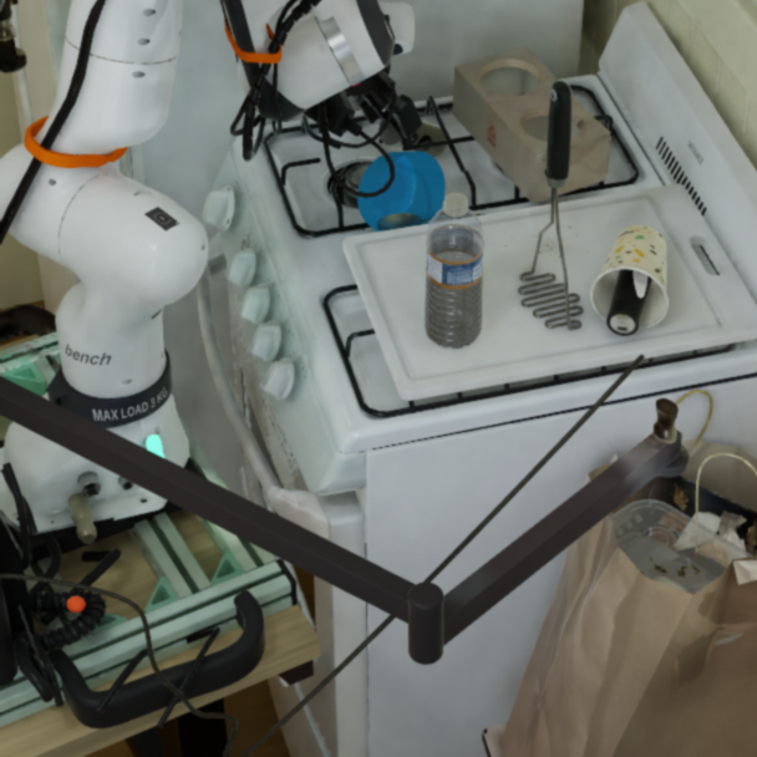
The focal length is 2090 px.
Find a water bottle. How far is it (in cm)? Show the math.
Location: (443, 323)
Endpoints: (425, 277), (482, 279)
Apparent size = √((482 − 425)² + (279 − 277)²) = 57 px
Actual size ≈ 6.4 cm
Depth = focal length × actual size ÷ apparent size = 2090 × 6.4 ÷ 57 = 234.7 cm
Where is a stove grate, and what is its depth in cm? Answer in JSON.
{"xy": [351, 336], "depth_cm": 243.2}
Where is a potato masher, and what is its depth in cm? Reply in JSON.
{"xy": [559, 153], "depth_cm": 230.1}
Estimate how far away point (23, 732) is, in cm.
211.4
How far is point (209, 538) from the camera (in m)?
2.320
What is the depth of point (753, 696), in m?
2.370
